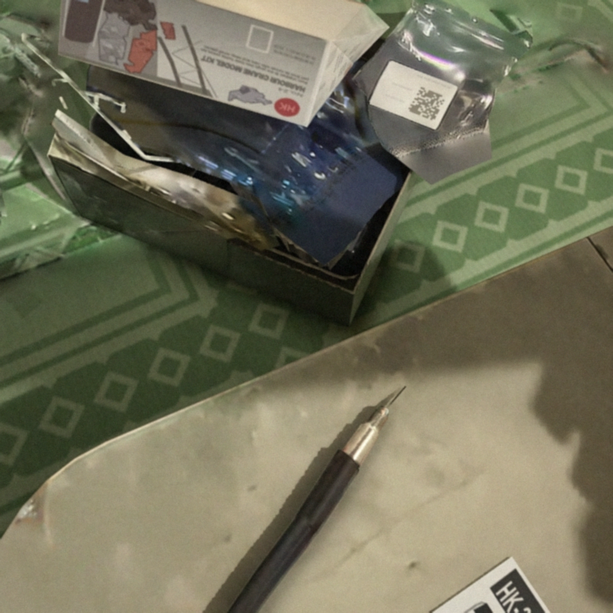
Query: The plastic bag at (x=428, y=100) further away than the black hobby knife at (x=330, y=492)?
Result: Yes
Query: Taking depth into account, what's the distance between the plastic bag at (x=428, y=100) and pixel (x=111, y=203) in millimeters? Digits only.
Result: 255
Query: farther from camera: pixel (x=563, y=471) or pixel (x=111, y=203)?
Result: pixel (x=111, y=203)
